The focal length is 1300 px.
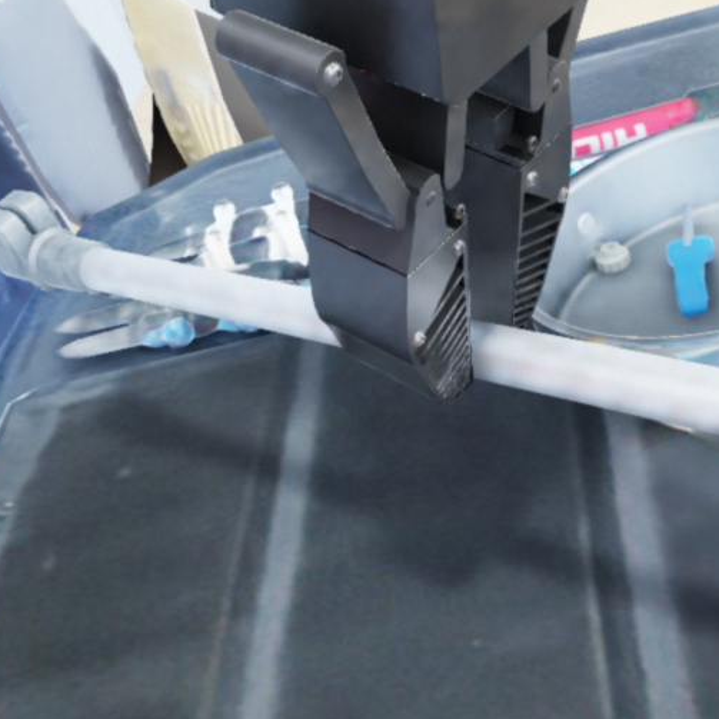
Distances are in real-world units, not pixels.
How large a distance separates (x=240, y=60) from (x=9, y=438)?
427 mm

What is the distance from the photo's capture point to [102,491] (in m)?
0.553

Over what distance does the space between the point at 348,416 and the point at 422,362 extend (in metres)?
0.247

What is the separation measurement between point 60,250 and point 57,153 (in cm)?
71.8

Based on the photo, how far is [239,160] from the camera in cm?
104.9

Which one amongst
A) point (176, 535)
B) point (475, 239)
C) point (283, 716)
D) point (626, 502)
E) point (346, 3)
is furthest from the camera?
point (176, 535)

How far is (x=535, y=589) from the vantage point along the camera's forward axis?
1.386ft

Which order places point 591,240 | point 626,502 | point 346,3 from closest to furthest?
point 346,3
point 626,502
point 591,240

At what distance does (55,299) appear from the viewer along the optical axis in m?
0.948

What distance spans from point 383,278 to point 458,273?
0.023 meters

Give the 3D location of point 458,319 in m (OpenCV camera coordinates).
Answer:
(0.023, -0.009, 0.298)

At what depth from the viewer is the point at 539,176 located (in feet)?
0.980

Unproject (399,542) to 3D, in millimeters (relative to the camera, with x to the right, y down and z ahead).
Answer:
(14, 65, 463)

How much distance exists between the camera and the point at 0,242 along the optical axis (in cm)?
43.9

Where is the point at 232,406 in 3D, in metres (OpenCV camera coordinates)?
(-0.056, 0.021, 0.574)

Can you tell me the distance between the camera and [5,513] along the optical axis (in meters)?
0.564

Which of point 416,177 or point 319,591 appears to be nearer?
point 416,177

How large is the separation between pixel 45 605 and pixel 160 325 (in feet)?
1.085

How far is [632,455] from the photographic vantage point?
0.462m

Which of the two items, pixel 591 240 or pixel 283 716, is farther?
pixel 591 240

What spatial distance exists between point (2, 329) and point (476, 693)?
97.7 centimetres

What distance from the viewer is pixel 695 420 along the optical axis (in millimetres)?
277
